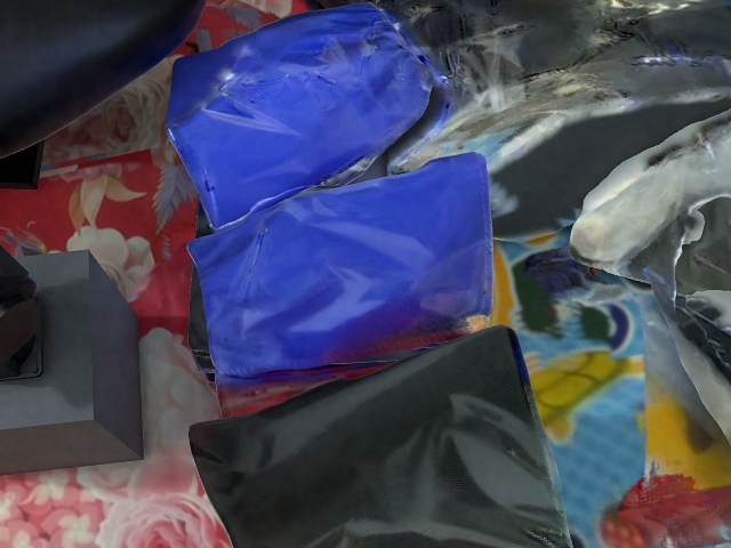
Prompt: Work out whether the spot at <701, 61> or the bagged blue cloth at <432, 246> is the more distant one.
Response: The spot at <701, 61>

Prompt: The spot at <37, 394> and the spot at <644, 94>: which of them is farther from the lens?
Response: The spot at <644, 94>

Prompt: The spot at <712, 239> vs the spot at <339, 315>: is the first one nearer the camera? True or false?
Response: False

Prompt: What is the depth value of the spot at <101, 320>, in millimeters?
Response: Around 930 mm

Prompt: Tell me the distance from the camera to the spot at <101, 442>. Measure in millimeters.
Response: Around 950 mm

